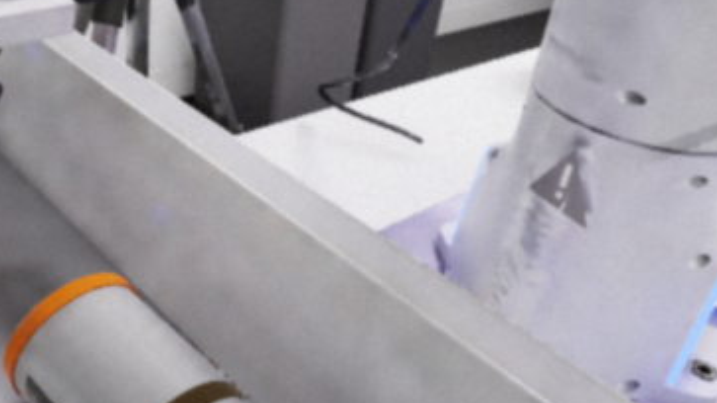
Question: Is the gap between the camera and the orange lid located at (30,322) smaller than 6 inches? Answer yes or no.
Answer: No.

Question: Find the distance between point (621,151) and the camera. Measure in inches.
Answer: 14.9 inches.

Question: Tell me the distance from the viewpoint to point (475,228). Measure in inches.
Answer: 18.5 inches.

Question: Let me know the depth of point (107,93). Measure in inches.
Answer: 17.3 inches.

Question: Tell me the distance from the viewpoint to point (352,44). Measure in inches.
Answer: 85.7 inches.

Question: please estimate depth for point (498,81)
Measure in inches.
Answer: 33.2 inches.

